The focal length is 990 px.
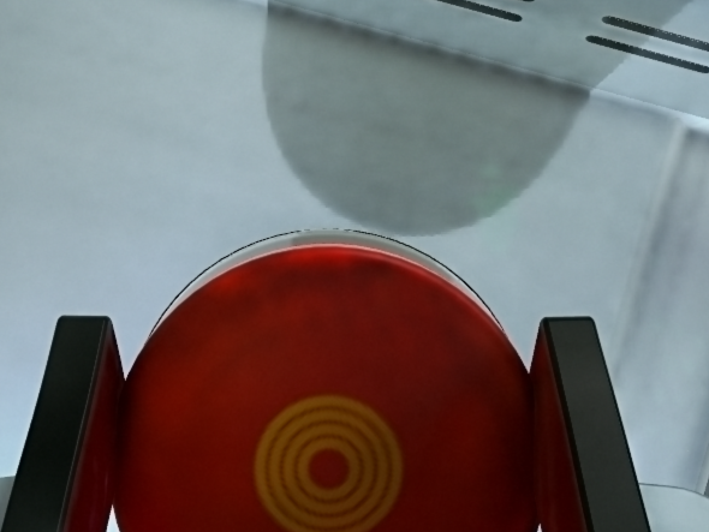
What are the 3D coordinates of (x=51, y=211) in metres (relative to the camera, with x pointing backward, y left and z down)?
(-0.259, 0.080, -0.014)

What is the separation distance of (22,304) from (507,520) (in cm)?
16.2

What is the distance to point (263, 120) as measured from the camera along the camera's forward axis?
25.9 cm

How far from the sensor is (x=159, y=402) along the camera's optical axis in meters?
0.141

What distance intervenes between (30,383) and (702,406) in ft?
0.584

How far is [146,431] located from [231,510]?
0.65 inches

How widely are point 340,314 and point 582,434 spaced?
38mm

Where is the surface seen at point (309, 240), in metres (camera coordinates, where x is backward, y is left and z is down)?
(-0.155, 0.007, -0.004)

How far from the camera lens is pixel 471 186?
0.262 metres

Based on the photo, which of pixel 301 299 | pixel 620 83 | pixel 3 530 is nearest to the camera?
pixel 3 530

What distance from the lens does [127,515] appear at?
0.463 feet

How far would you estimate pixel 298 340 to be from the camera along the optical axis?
0.141 metres

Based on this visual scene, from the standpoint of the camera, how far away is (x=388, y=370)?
5.57 inches

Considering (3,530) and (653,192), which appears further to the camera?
(653,192)

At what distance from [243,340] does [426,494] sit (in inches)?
1.34

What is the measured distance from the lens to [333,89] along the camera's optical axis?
0.852 ft

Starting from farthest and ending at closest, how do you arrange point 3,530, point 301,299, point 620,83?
point 620,83, point 301,299, point 3,530

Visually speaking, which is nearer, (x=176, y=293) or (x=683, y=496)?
(x=683, y=496)

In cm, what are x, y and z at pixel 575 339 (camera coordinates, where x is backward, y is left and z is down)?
(-13.4, -3.0, 1.0)

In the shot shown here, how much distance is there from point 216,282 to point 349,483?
3.4cm

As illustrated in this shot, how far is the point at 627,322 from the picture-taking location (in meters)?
0.273

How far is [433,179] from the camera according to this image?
26.1 centimetres

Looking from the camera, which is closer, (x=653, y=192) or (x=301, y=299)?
(x=301, y=299)
